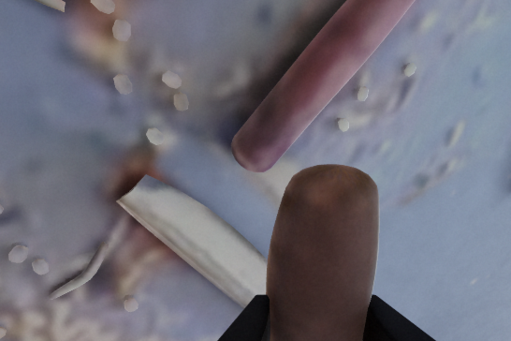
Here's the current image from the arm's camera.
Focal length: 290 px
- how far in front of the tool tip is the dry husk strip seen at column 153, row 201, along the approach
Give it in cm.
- 6.7 cm.
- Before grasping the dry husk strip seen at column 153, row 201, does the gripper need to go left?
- yes
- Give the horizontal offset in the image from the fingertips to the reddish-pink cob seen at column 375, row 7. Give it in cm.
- 3.8 cm to the right, roughly.
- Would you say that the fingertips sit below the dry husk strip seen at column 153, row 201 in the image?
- Yes.
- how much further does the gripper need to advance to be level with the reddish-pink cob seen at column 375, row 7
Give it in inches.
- 3.2 in.
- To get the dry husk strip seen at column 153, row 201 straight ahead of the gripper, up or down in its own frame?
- Shift up.
